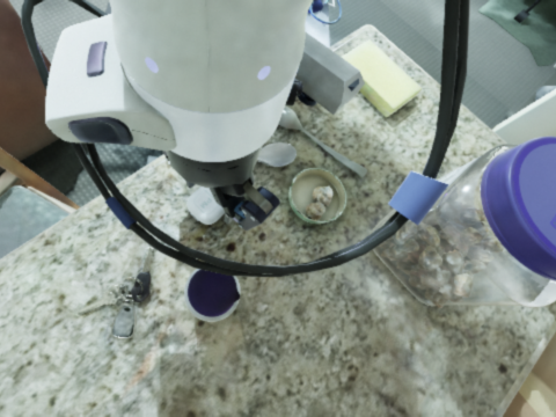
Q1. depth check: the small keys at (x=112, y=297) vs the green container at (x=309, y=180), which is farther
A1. The green container.

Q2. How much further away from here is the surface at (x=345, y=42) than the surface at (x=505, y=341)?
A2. 10.8 centimetres.

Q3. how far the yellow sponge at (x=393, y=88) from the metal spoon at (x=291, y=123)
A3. 16.9 centimetres.

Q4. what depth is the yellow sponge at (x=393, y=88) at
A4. 45.4 centimetres.

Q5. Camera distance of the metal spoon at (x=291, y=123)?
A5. 40.9 centimetres.

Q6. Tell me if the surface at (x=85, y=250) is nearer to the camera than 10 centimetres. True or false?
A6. False.

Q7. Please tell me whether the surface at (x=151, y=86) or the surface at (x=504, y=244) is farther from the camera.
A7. The surface at (x=504, y=244).

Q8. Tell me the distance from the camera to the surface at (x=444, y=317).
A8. 37.9 centimetres.

